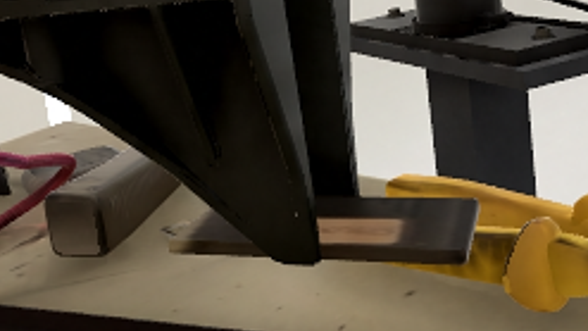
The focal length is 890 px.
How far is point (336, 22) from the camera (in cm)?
24.9
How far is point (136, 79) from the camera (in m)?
0.229
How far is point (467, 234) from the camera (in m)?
0.222
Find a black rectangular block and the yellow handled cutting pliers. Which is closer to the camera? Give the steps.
Black rectangular block: pixel (401, 229), depth ≈ 23.0 cm
Yellow handled cutting pliers: pixel (543, 234), depth ≈ 27.4 cm
Depths: 23.0 < 27.4
Closer: black rectangular block
